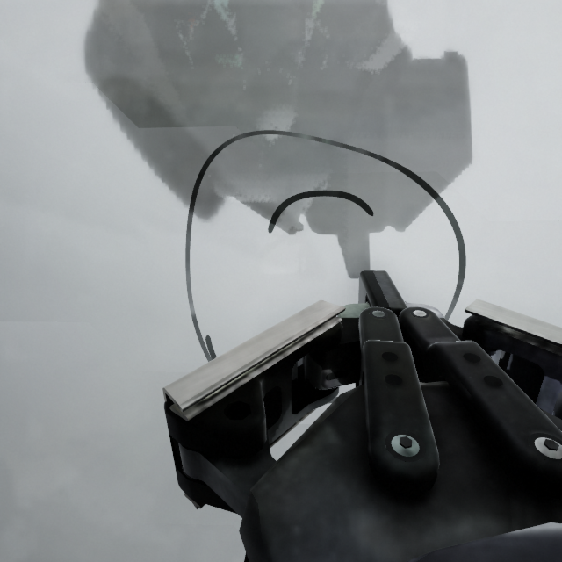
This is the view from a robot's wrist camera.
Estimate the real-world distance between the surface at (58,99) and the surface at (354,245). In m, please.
Approximately 0.169 m.
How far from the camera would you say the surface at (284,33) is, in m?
Approximately 0.193 m.
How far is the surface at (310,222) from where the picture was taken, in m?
Approximately 0.189 m.
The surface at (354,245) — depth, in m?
Approximately 0.188 m.
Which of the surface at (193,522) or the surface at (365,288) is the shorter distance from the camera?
The surface at (365,288).
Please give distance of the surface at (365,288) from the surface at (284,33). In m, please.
Approximately 0.138 m.
